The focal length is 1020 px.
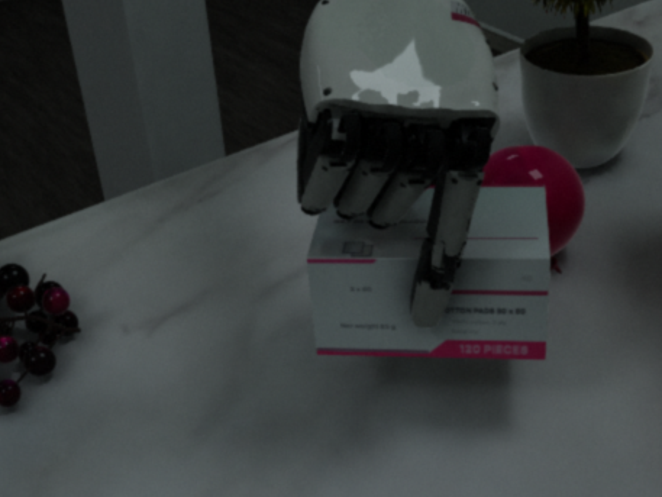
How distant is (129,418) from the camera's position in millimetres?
590

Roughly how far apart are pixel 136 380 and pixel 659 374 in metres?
0.31

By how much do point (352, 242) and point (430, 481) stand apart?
0.13 meters

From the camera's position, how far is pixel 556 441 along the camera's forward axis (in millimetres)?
556

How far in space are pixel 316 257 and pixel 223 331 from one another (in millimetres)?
151

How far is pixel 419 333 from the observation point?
21.36 inches

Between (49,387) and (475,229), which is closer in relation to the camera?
(475,229)

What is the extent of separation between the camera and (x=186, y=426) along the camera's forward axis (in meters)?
0.58

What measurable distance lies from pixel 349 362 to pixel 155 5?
69.5 cm

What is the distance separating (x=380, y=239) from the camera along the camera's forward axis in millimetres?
537

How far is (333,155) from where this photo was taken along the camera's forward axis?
1.549 feet

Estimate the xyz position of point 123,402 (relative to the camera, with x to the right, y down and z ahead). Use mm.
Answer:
(-124, 92, 602)

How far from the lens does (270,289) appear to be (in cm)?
69.2

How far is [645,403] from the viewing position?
57.7 centimetres

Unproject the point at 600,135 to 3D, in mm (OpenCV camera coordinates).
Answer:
(199, -83, 768)

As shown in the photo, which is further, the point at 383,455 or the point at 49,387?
the point at 49,387

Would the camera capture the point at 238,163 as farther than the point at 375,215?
Yes
